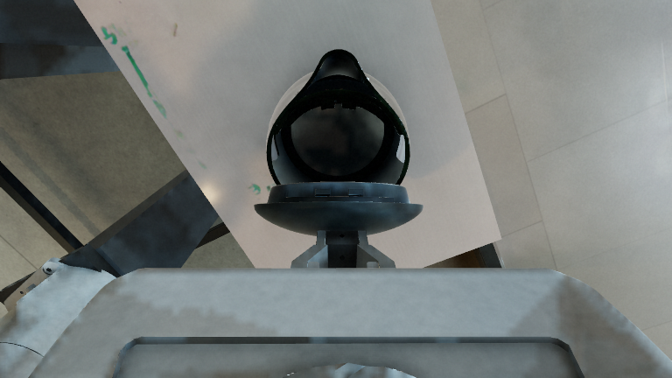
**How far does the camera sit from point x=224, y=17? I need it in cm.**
38.9

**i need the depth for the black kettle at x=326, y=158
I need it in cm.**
42.9

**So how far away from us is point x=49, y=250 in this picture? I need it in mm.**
1405

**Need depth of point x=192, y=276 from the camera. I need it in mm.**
131

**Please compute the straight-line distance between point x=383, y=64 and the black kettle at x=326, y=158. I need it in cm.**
14.6

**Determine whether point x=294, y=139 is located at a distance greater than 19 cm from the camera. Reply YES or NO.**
YES

